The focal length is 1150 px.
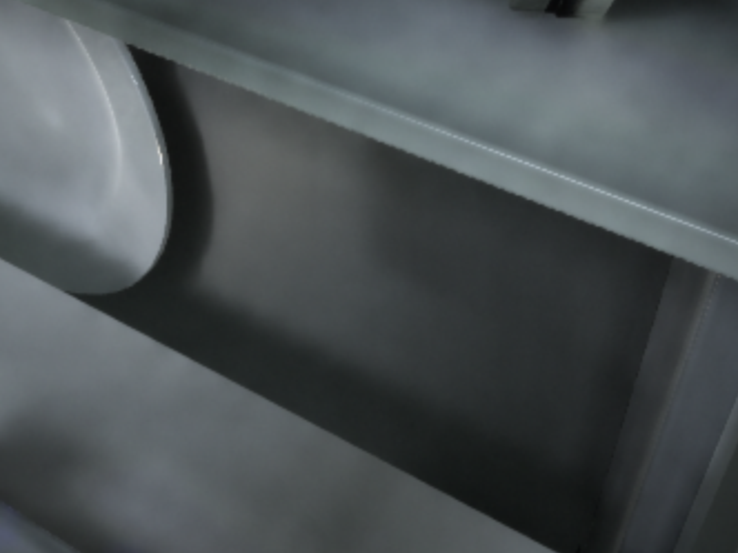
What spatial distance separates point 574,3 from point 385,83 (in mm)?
28

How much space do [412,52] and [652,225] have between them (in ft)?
0.136

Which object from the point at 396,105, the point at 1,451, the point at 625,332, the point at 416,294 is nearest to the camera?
the point at 396,105

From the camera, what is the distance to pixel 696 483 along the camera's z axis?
0.262m

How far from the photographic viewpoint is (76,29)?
14.33 inches

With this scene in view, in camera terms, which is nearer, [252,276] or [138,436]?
[138,436]

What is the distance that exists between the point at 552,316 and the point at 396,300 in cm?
5.8

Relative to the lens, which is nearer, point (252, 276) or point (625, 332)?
point (625, 332)

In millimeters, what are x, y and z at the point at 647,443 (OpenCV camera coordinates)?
(84, 50, 354)

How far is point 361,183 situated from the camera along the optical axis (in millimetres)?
357

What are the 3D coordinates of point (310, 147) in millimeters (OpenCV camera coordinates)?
(-18, -40, 360)

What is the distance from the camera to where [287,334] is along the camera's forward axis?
1.411ft

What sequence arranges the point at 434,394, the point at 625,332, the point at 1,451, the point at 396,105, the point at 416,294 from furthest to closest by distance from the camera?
the point at 434,394
the point at 416,294
the point at 625,332
the point at 1,451
the point at 396,105

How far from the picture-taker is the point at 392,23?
16.0 centimetres

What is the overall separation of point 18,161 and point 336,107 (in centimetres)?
33.0

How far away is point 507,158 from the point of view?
0.141m

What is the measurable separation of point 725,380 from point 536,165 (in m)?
0.117

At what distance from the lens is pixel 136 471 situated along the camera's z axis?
27.4 centimetres

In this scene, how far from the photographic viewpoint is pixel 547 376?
36.6 centimetres

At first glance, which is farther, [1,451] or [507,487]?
[507,487]

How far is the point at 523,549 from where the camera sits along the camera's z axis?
263 millimetres

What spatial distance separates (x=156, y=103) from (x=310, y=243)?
0.231ft

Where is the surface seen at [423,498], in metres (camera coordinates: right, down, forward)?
(0.013, 0.052, 0.272)
